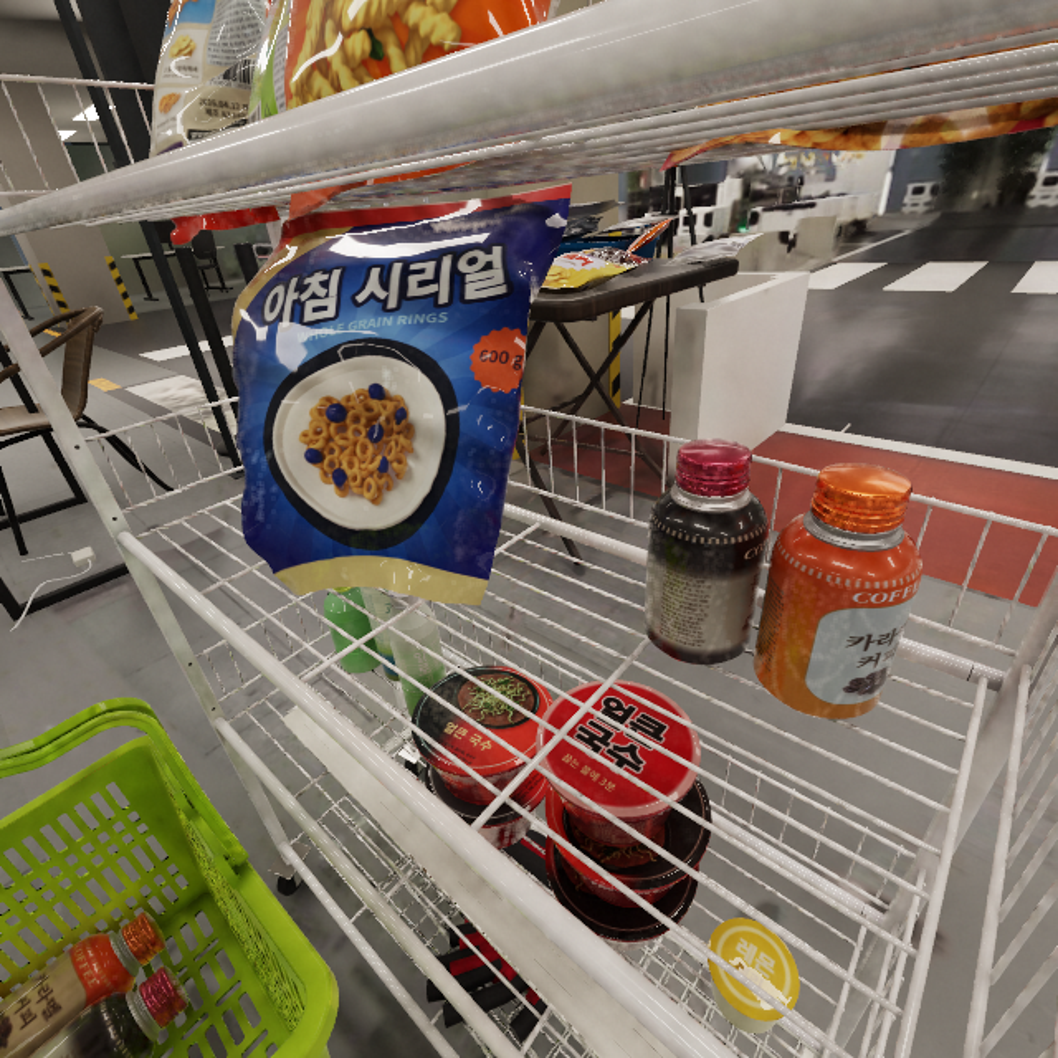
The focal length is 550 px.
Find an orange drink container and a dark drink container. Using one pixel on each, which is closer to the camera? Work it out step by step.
Orange drink container: pixel (843, 662), depth ≈ 26.6 cm
Dark drink container: pixel (693, 617), depth ≈ 31.0 cm
Comparison: 26.6 < 31.0
Closer: orange drink container
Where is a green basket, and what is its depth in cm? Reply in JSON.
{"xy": [305, 979], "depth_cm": 30.5}
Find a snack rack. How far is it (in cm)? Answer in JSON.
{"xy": [586, 946], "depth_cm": 21.0}
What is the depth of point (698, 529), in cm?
28.7
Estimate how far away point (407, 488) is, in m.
0.348
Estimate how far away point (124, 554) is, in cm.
55.1
